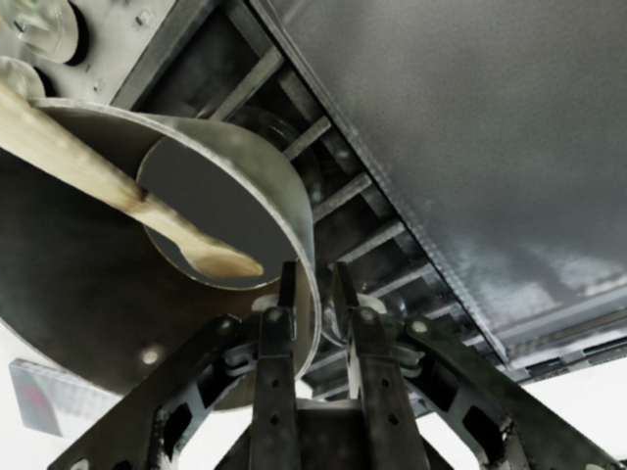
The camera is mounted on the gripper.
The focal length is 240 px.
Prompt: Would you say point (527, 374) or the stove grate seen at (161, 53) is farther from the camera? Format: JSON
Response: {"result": "point (527, 374)"}

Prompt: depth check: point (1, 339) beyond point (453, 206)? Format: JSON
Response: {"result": true}

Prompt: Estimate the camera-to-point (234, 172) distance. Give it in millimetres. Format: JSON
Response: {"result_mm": 81}

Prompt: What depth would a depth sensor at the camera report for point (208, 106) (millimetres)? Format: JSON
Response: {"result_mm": 237}

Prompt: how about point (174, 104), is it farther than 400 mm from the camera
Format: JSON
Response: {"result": false}

